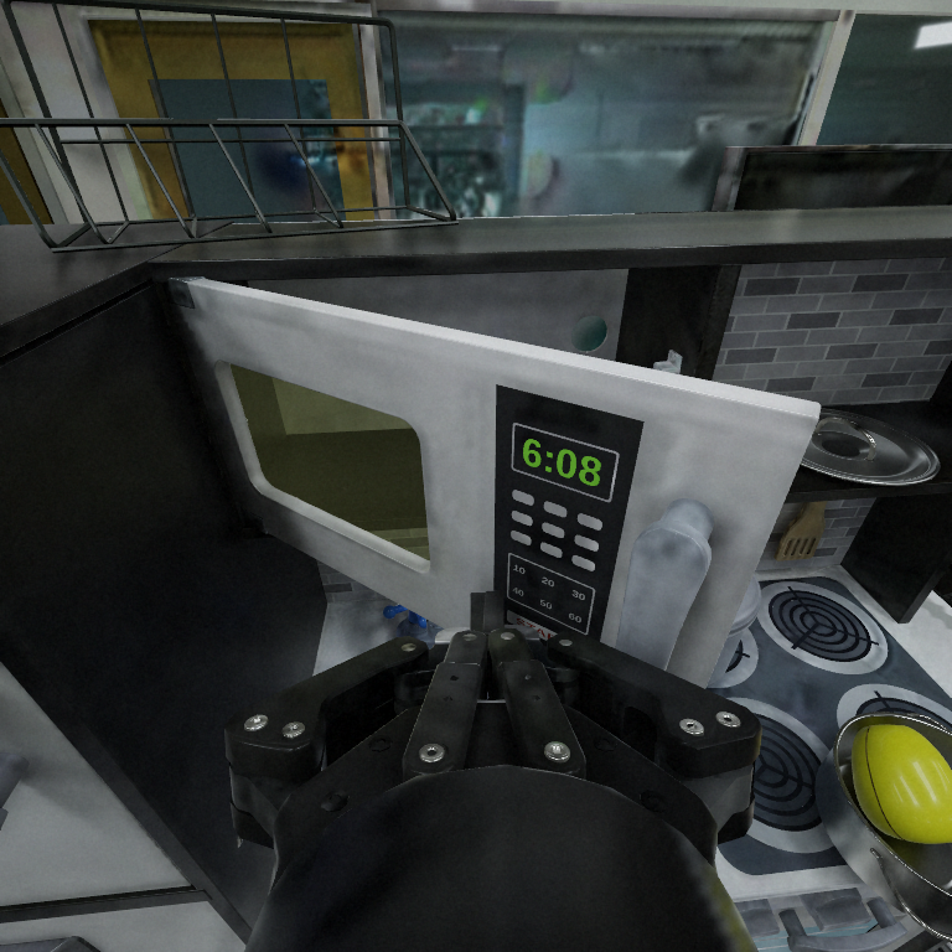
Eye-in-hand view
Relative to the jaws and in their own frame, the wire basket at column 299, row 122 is 4 in left, 9 in up and 4 in forward.
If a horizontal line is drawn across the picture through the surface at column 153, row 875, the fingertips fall above it.
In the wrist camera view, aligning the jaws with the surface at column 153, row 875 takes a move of 7 in left and 6 in down.
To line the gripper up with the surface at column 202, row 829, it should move 6 in left and 5 in down.
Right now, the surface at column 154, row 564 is 6 in from the gripper tips.
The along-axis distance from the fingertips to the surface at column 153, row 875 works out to 1 in.
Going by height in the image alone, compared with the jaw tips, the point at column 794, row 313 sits higher.
